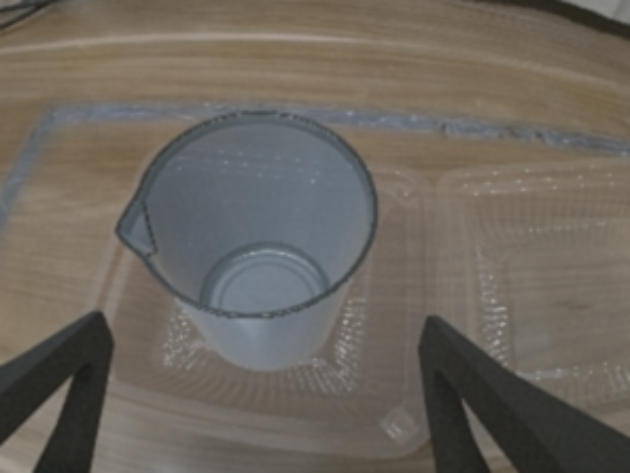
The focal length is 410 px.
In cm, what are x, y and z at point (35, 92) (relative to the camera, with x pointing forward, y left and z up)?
(27.3, 23.8, 11.8)

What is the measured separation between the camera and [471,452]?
0.087 m

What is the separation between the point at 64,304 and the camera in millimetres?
191

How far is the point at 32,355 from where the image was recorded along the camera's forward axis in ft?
0.235

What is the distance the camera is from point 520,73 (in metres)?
0.315

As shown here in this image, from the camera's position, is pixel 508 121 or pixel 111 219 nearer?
pixel 111 219

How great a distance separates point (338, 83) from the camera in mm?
287

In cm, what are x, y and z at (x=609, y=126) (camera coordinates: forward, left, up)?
(29.2, -26.8, 9.1)

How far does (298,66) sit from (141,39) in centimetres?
15.0

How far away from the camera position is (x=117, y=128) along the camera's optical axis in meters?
0.255

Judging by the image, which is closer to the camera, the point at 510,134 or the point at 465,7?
the point at 510,134

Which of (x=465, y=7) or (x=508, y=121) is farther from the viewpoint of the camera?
(x=465, y=7)

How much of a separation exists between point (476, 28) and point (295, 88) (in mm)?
212

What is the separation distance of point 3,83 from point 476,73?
429mm

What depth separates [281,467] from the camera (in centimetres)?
16.4

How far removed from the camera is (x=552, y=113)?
0.954ft

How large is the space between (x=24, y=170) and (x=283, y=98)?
19.5cm
